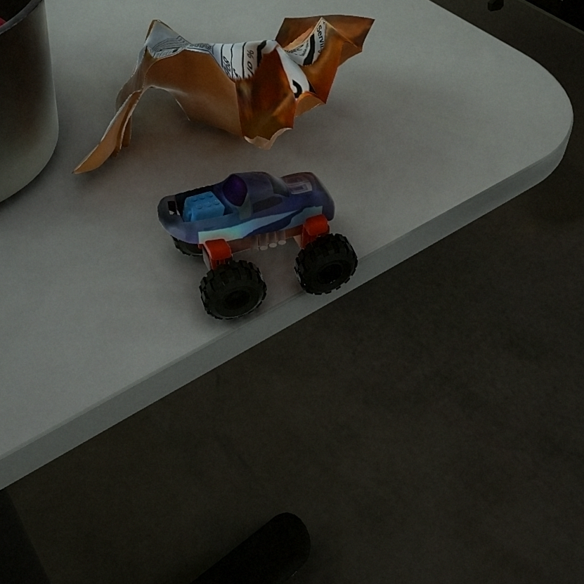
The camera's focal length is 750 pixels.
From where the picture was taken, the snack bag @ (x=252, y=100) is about 0.333 meters away.
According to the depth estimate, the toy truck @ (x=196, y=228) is 0.286 meters from the camera.
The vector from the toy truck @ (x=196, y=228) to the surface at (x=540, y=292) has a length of 1.186 meters.
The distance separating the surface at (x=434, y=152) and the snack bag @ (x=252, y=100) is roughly 0.113 meters.
